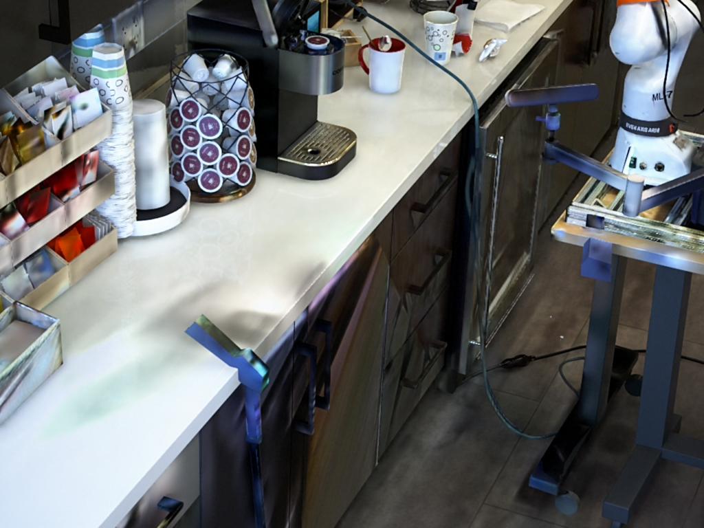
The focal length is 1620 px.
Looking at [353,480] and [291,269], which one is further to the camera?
[353,480]

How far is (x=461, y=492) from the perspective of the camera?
3.983 meters

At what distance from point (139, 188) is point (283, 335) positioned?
472 millimetres

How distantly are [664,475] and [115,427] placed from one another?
180.3 cm

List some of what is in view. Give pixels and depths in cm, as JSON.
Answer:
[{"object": "white mug", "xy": [384, 68], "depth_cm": 386.6}, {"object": "coffee pod carousel", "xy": [192, 108], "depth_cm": 330.8}]

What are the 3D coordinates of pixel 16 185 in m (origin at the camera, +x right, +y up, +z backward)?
(-0.592, 0.138, -2.859)

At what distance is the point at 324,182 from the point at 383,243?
187mm

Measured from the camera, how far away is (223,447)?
9.698ft

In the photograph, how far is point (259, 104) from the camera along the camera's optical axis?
347.0 cm

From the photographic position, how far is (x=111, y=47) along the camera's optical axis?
10.177 feet

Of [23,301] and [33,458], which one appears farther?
[23,301]

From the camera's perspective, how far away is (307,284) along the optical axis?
3155 mm

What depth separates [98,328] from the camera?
2993 millimetres

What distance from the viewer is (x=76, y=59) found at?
314.4cm

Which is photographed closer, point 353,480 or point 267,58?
point 267,58

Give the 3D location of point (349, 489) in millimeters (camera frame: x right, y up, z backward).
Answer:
(-6, -523, -3747)

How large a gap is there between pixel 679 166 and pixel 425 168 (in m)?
0.570

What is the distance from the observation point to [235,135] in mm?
3398
